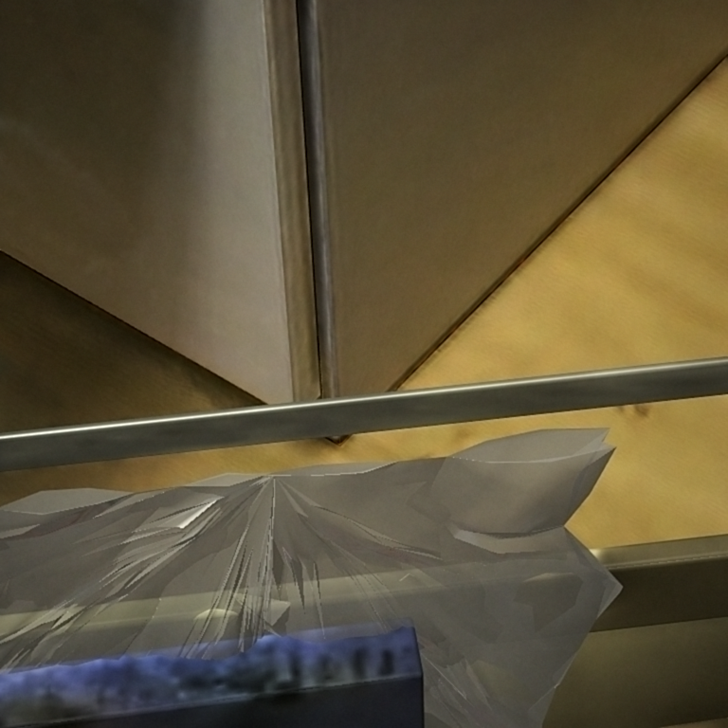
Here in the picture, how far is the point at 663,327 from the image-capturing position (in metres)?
1.14

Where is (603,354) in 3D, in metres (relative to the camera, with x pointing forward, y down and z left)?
(1.131, -0.004, -0.109)

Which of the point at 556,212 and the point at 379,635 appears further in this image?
the point at 556,212

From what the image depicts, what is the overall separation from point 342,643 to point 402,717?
0.086 ft

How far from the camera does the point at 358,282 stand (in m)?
1.04

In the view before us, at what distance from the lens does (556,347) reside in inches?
44.69

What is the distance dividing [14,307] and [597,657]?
0.53m

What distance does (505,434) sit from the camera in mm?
1101

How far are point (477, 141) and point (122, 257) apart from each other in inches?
6.32

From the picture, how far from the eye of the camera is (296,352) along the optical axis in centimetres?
102.3

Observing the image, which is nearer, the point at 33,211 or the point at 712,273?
the point at 33,211

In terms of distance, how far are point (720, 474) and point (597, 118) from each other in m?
0.19

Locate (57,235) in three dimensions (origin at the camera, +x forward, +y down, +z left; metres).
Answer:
(1.081, -0.056, 0.133)

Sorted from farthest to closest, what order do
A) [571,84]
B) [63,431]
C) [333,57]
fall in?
[571,84], [333,57], [63,431]

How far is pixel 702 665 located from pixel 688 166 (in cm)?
54.6

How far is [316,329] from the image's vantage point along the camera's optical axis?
1.03 m

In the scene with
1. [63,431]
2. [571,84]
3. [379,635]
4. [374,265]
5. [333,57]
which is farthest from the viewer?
[571,84]

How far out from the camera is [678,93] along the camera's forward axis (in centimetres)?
123.5

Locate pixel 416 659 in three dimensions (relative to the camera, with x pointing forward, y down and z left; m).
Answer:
(0.654, 0.078, -0.014)

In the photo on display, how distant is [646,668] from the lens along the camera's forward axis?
700mm

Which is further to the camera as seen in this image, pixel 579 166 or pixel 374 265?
pixel 579 166

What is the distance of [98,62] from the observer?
38.30 inches

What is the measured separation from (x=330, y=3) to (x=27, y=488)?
0.939 ft
